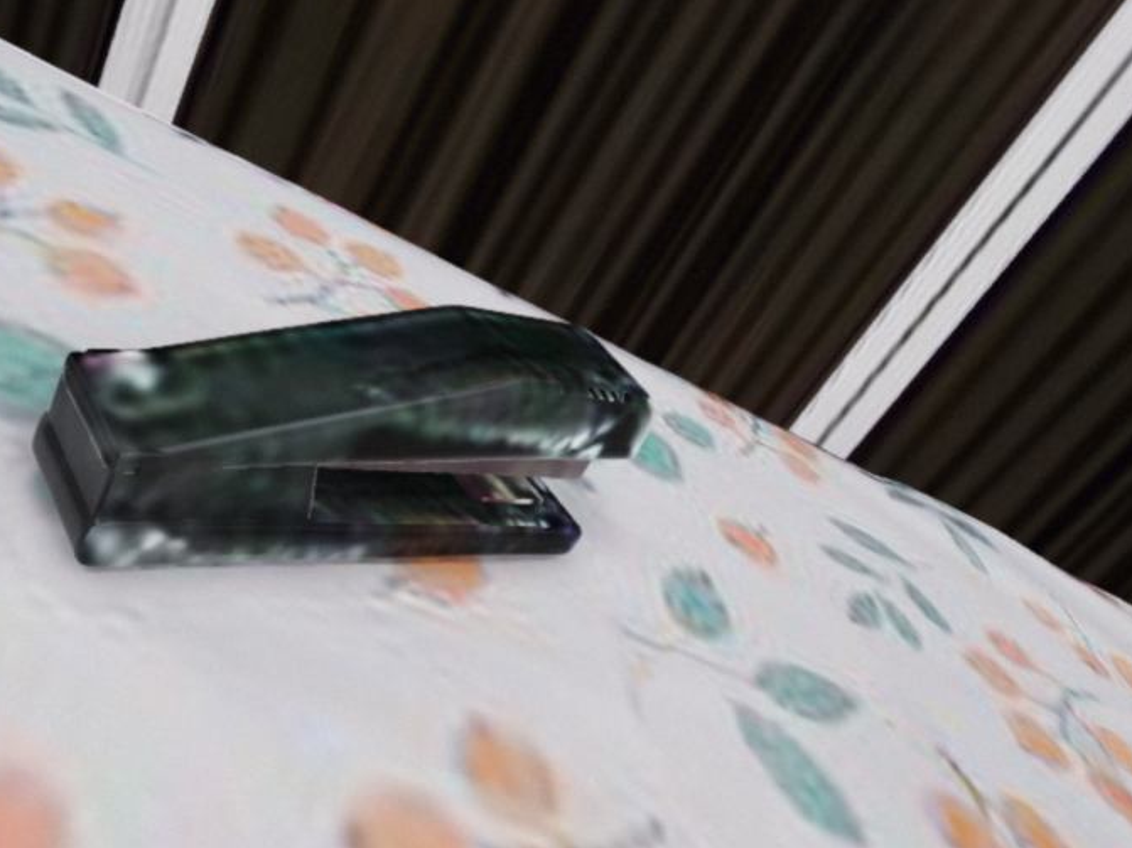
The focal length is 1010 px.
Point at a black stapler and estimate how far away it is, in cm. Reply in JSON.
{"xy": [301, 459], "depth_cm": 17.3}
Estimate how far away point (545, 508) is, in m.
0.236
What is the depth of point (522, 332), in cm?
21.0
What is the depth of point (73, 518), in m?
0.162
